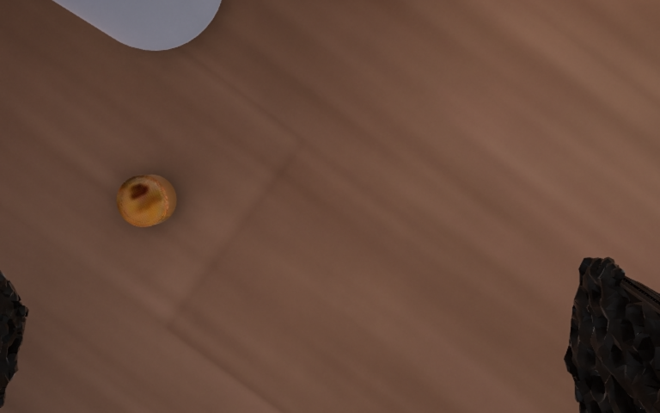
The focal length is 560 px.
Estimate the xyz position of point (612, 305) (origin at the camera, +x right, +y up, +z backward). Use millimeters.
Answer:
(40, -14, -79)

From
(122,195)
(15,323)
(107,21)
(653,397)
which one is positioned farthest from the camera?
(122,195)

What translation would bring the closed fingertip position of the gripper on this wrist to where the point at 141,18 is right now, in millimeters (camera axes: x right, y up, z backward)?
(-90, 110, -193)

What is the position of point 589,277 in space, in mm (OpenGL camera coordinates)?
(39, -11, -84)

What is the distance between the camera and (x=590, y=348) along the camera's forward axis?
0.09 metres

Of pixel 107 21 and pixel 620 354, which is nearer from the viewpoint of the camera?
pixel 620 354

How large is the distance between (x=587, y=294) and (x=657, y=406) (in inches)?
0.86

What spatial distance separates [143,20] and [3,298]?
0.23m

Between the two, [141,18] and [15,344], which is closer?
[15,344]

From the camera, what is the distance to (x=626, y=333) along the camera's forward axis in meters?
0.08

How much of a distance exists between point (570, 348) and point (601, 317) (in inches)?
0.50

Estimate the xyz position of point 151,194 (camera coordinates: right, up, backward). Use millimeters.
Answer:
(-109, 8, -340)

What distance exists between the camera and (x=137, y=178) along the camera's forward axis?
33.9 cm

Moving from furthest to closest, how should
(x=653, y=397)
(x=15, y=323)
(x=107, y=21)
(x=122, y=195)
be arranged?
1. (x=122, y=195)
2. (x=107, y=21)
3. (x=15, y=323)
4. (x=653, y=397)

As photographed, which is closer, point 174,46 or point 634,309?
point 634,309

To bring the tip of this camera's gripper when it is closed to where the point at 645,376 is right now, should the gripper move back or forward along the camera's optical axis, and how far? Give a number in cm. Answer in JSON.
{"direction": "back", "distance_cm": 2.1}

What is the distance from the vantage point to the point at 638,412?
7.9 cm

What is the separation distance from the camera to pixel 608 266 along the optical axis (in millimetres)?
80

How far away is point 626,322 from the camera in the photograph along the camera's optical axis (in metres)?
0.08

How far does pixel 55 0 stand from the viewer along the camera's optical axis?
10.26 inches

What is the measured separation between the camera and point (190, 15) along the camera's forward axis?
1.033ft

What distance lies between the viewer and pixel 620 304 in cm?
7.8

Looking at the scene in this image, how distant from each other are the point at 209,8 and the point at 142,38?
43 mm

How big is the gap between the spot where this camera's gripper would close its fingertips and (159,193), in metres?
0.27

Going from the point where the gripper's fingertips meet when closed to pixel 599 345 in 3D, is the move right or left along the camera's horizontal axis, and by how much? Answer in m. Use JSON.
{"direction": "right", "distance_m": 0.046}
